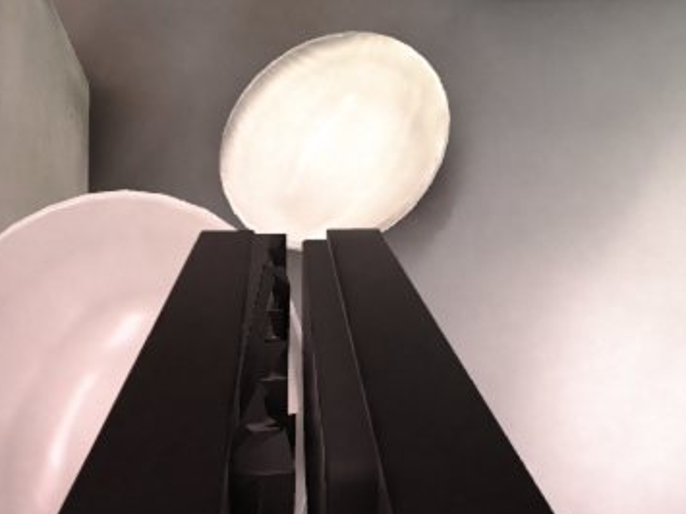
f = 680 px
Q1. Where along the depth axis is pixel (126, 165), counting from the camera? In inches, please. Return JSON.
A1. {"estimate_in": 10.7}

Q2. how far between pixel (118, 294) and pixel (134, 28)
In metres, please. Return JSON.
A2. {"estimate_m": 0.212}

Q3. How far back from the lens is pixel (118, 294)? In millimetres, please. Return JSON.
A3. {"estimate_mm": 121}

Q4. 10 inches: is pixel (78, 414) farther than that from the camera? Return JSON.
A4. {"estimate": false}

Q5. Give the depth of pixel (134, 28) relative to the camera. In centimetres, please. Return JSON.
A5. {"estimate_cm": 29.6}

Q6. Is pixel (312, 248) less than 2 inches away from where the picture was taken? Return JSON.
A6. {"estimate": false}

